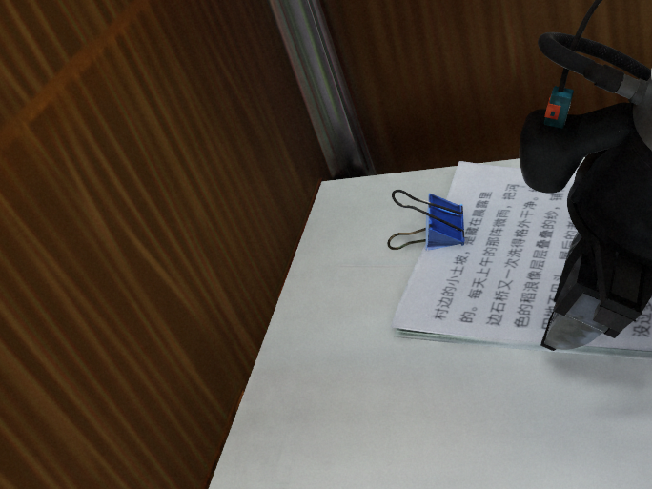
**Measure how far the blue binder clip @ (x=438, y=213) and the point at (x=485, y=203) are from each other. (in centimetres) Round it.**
approx 5 cm

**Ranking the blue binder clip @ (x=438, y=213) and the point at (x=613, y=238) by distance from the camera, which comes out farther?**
Probably the blue binder clip @ (x=438, y=213).

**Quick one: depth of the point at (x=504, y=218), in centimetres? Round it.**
The point at (x=504, y=218) sits about 63 cm away.

